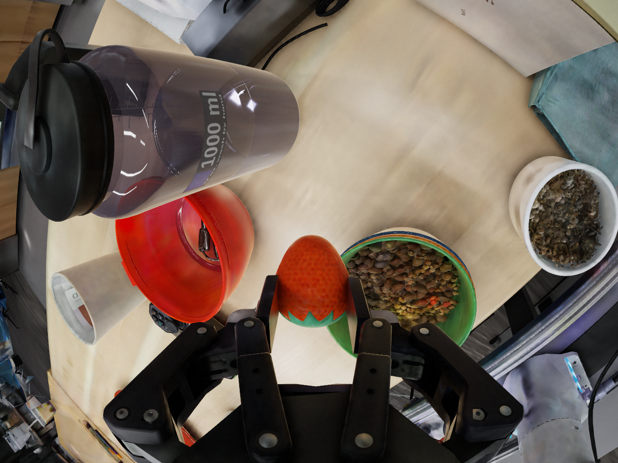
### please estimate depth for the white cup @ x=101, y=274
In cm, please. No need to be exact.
The white cup @ x=101, y=274 sits about 34 centimetres away.

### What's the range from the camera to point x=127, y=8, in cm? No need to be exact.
29 centimetres or so.

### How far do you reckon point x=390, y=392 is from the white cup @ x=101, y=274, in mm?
About 1593 millimetres.

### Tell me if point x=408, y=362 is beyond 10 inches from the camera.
No

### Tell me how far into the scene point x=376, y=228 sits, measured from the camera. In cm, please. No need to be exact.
Roughly 28 centimetres.

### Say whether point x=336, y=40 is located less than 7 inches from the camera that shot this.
No

